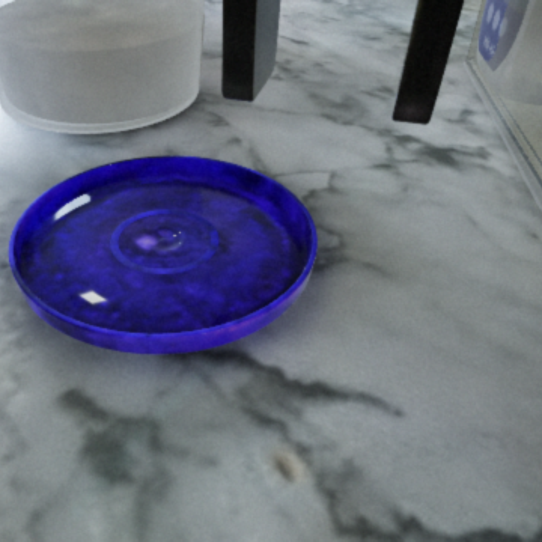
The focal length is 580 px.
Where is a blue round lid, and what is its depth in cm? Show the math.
Position in the image: (98, 243)
Endpoints: (9, 255), (316, 255)
Apparent size = 316 − 9 = 307 px
Real size ≈ 8.6 cm
Distance from the camera = focal length × real size ÷ apparent size = 580 × 8.6 ÷ 307 = 16.2 cm
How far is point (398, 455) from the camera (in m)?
0.116
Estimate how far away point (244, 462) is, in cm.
11.5
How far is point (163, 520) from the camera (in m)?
0.106
